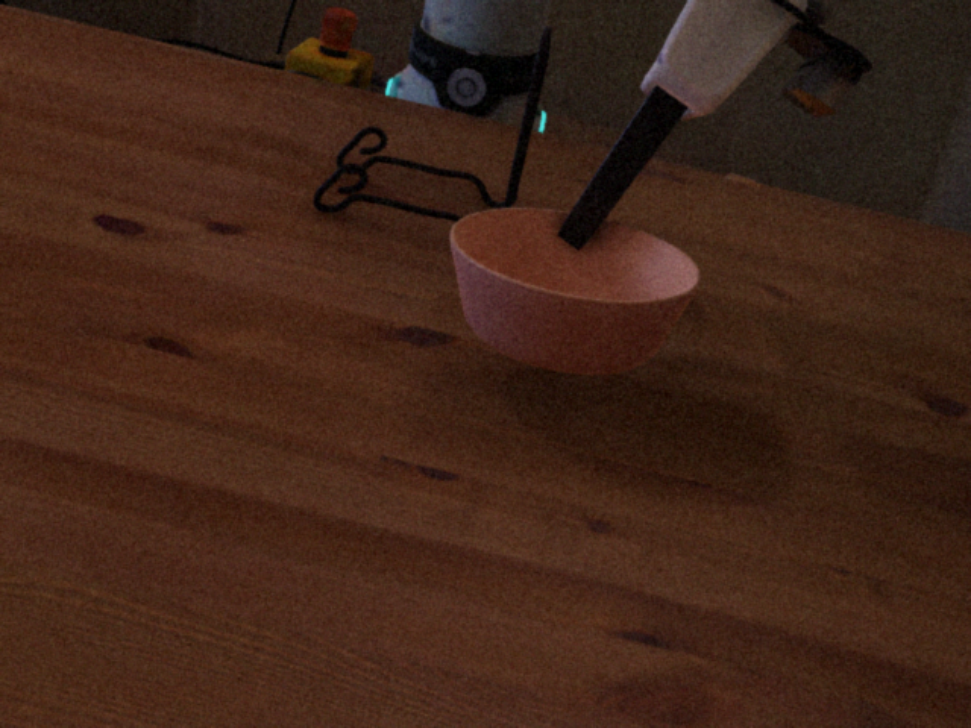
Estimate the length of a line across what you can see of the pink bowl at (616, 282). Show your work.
Real size ≈ 11.2 cm
Opposite edges: (455, 269), (679, 315)
Size in the image = √((679 - 455)² + (315 - 269)²) = 229 px
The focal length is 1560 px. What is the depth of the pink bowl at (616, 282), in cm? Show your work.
Depth = focal length · real size / size in the image = 1560 · 11.2 / 229 = 76.3 cm
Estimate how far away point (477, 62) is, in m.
1.36
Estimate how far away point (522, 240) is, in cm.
84.1
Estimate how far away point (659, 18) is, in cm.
178.8
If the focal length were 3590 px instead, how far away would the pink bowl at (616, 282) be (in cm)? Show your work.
Depth = focal length · real size / size in the image = 3590 · 11.2 / 229 = 175.6 cm
